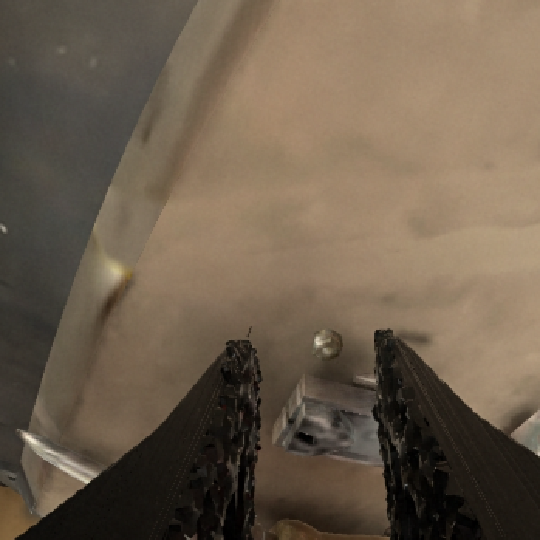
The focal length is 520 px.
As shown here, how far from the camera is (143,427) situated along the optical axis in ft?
0.469

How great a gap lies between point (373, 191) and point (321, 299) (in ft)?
0.091

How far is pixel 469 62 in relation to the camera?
0.080 meters

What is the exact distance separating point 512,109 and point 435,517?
70 mm

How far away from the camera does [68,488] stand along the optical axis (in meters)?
0.170

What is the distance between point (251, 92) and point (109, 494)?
2.62 inches

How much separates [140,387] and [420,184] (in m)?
0.087

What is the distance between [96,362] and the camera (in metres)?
0.128

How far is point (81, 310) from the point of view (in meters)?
0.127

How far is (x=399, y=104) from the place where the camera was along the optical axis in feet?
0.280

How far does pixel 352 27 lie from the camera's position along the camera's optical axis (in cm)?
7.8

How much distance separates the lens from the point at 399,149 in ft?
0.296

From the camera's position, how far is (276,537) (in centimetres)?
15.8

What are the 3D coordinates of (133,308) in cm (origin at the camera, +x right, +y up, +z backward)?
(-3.1, -0.9, -11.6)

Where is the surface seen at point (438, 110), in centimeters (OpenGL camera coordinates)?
(3.0, 2.8, -8.5)

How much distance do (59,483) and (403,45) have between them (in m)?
0.178

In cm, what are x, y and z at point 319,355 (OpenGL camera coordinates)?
(1.1, -1.9, -11.5)

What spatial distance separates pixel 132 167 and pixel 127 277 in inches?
0.95
